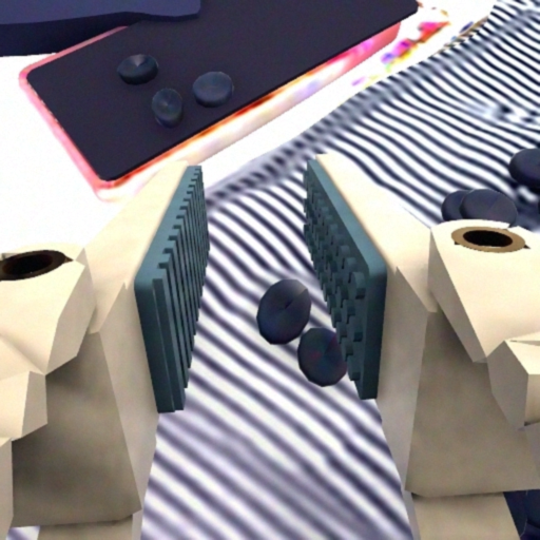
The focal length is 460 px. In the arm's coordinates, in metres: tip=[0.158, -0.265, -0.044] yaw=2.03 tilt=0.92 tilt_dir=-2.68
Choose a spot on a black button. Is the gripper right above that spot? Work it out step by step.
Black button: pixel (293, 312)
Going straight down, the gripper lands at: (258, 273)
Error right in the image ≈ 0.008 m
Error up in the image ≈ -0.013 m
Image right, in the arm's axes = (cos(yaw), sin(yaw)) = (cos(2.03), sin(2.03)) = (-0.443, 0.896)
Image up, in the arm's axes = (-sin(yaw), cos(yaw)) = (-0.896, -0.443)
Move = error right × image right + error up × image up = 0.008 × (-0.443, 0.896) + (-0.013) × (-0.896, -0.443) = (0.008, 0.013) m
Goal = tip + move = (0.158, -0.265) + (0.008, 0.013) = (0.166, -0.252) m
Length of the move = √(0.008² + 0.013²) = 0.015 m
Lined up (within 0.02 m)? 0.015 < 0.02, so yes
